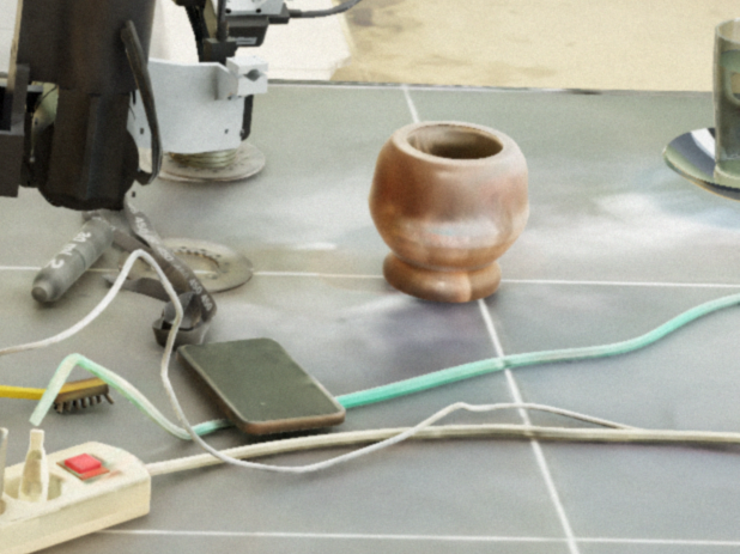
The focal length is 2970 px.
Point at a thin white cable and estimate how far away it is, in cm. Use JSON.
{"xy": [99, 306], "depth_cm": 174.1}
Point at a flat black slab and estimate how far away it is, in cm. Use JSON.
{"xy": [268, 395], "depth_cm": 198.5}
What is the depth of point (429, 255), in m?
2.152
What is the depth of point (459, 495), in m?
1.899
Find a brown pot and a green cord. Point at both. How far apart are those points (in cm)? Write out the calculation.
Brown pot: pixel (469, 211), depth ~ 213.0 cm
Green cord: pixel (657, 332), depth ~ 213.0 cm
Offset across the image ~ 16.0 cm
Depth offset = 213.0 - 213.0 = 0.0 cm
Straight-line distance = sqrt(offset across the image**2 + depth offset**2) = sqrt(16.0**2 + 0.0**2) = 16.0 cm
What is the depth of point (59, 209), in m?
2.306
